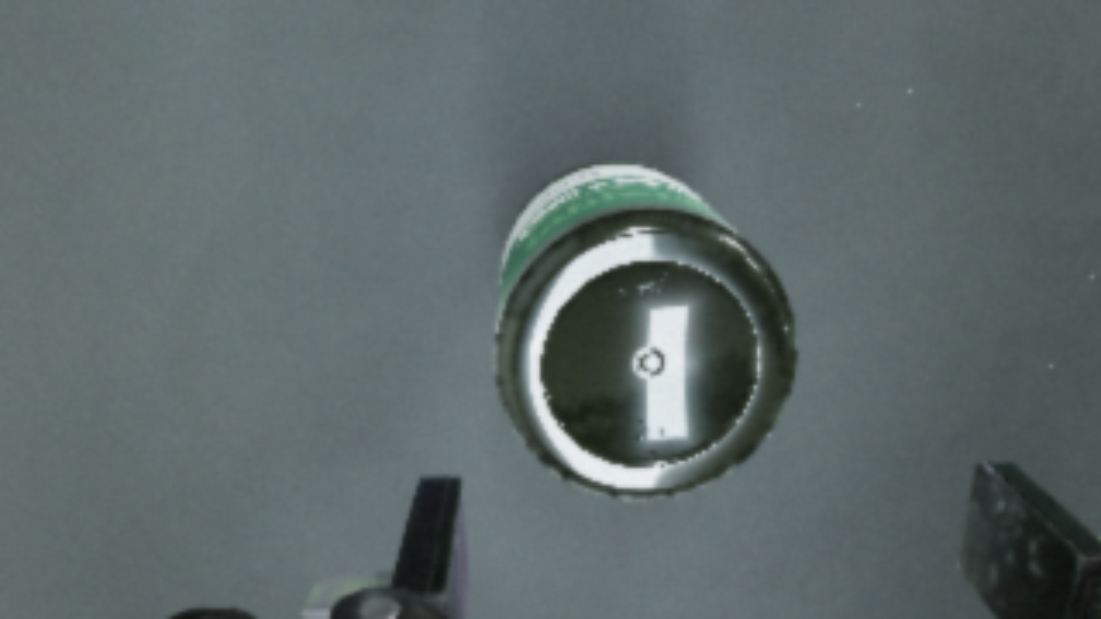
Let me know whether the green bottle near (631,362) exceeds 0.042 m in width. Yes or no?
yes
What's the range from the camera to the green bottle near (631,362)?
around 0.201 m
